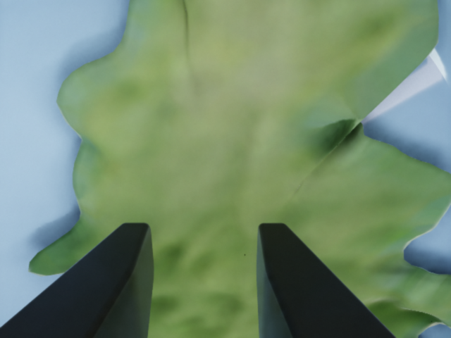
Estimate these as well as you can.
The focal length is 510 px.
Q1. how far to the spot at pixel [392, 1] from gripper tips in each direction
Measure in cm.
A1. right: 3.5 centimeters; up: 3.2 centimeters; forward: 3.6 centimeters

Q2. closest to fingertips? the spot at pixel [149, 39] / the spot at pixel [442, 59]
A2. the spot at pixel [149, 39]

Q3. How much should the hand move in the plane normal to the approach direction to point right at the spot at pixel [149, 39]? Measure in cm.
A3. left: 1.2 centimeters; up: 2.5 centimeters

